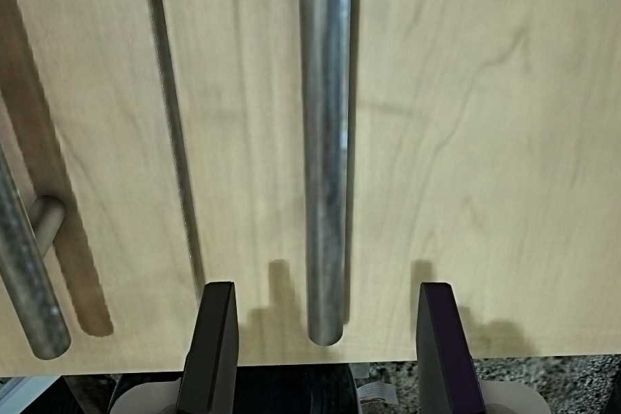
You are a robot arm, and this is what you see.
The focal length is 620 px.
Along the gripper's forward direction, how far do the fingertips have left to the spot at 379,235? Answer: ~65 millimeters
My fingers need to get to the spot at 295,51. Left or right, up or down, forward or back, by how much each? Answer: left 8 millimeters, up 45 millimeters, forward 57 millimeters
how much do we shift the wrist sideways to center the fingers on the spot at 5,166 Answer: left 84 millimeters
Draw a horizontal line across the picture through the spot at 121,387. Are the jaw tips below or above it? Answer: above
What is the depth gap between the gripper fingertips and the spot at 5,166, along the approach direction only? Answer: ~28 millimeters
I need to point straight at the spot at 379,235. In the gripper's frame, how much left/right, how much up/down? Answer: right 20 millimeters, down 26 millimeters
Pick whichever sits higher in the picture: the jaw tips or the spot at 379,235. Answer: the spot at 379,235
